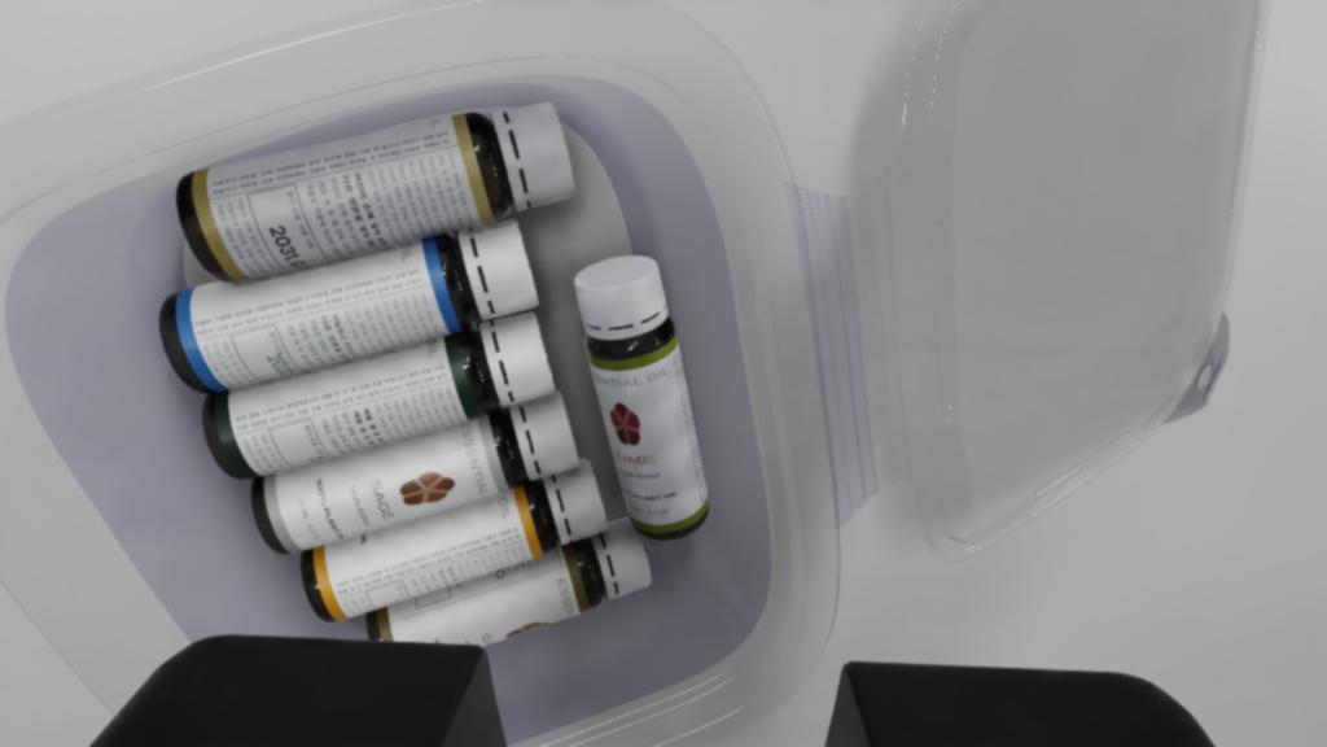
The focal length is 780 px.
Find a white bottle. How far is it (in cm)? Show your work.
Position in the image: (633, 380)
Endpoints: (609, 441), (693, 422)
Apparent span = sqrt((693 - 609)^2 + (441 - 422)^2) = 86 px
True span: about 2.3 cm
Distance from the camera = focal length * true span / apparent span = 780 * 2.3 / 86 = 20.9 cm
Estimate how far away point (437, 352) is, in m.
0.184
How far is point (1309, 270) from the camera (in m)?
0.275
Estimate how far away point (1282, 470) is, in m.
0.323
